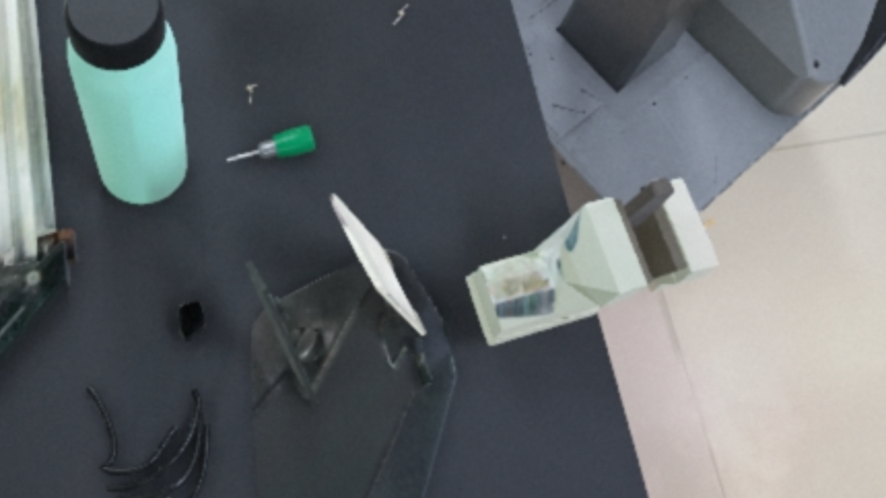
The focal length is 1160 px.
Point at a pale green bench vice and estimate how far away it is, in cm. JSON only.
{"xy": [518, 303], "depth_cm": 73.3}
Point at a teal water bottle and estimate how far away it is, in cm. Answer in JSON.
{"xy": [139, 138], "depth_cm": 69.5}
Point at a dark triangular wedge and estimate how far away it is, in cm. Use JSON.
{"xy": [5, 322], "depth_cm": 73.0}
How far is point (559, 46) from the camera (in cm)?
157.9
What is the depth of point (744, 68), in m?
1.566
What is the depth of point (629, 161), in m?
1.515
